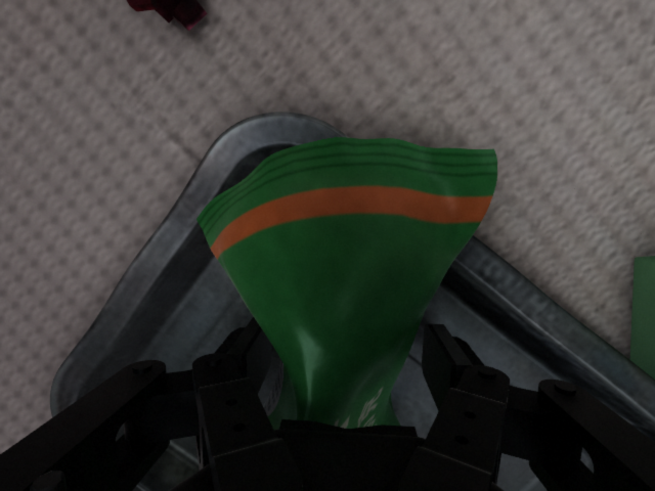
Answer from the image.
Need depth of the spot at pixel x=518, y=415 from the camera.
9.7 centimetres.
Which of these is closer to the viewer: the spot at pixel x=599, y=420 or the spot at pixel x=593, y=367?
The spot at pixel x=599, y=420.
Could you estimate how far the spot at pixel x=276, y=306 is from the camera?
9.3 centimetres.
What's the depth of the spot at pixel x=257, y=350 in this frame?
12.9 centimetres.
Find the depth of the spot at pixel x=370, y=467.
7.0 centimetres.
